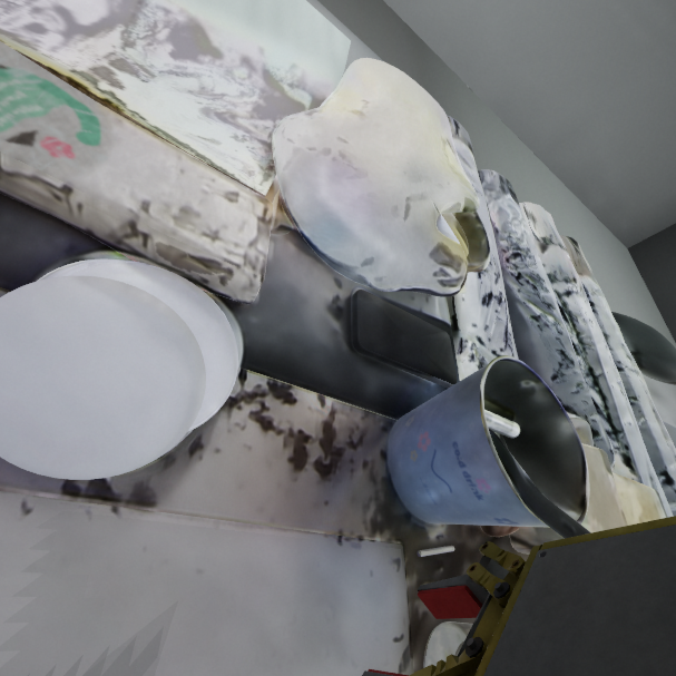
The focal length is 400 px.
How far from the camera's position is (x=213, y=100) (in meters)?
0.431

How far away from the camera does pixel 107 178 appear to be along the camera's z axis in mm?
286

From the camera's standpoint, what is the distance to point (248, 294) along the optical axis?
345 mm

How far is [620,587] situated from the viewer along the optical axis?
0.516 ft

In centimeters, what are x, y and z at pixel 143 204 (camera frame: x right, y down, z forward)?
(-14.5, -10.0, 29.3)

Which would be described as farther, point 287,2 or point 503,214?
point 503,214

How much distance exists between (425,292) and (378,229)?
8.9 centimetres

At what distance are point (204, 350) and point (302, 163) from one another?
23.2cm

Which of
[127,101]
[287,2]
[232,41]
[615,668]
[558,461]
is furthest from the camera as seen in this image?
[287,2]

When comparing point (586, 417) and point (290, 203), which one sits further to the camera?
point (586, 417)

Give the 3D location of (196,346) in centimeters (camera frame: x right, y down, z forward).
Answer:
(-10.6, 0.7, 29.5)

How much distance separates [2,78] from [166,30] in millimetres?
232

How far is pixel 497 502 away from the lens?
31.8cm

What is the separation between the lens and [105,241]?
0.296m

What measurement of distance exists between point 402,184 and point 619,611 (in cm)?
43.4

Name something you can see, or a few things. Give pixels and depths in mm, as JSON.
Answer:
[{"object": "blue cup", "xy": [441, 442], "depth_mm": 352}, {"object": "white disc", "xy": [101, 394], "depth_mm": 242}, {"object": "mobile phone", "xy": [421, 355], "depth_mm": 476}, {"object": "white plastic bag", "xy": [361, 168], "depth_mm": 445}]

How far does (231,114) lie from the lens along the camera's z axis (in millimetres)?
439

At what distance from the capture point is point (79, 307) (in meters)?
0.256
